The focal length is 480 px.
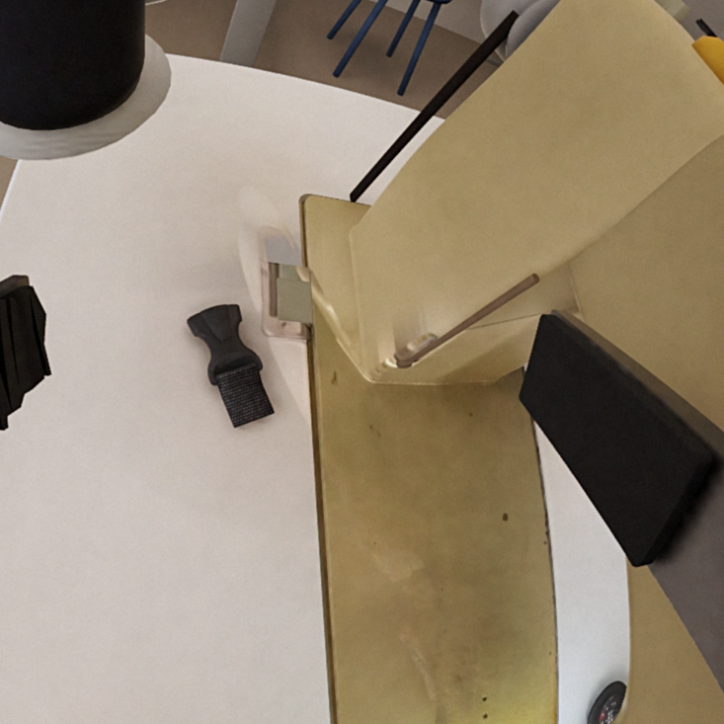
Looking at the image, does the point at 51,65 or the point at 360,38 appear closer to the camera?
the point at 51,65

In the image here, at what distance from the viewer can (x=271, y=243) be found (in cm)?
30.3

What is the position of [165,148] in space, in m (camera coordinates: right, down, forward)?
(-0.136, -0.148, 0.292)

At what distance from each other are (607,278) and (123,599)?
258 millimetres

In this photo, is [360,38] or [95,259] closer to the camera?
[95,259]

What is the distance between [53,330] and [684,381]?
0.288 meters

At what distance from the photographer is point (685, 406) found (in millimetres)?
57

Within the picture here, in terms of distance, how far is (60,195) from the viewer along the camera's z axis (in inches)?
9.73

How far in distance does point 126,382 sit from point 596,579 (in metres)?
0.369

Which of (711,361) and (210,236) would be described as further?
(210,236)

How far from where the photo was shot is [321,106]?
0.373 m

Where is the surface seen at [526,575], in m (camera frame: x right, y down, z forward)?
(0.118, 0.150, 0.304)

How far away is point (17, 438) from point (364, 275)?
23.1cm

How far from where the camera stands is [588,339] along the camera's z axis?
77 millimetres

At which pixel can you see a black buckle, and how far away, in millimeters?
(233,366), 260 millimeters

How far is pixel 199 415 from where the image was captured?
0.812 feet

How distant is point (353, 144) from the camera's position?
370 mm

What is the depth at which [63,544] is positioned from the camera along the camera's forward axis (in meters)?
0.194
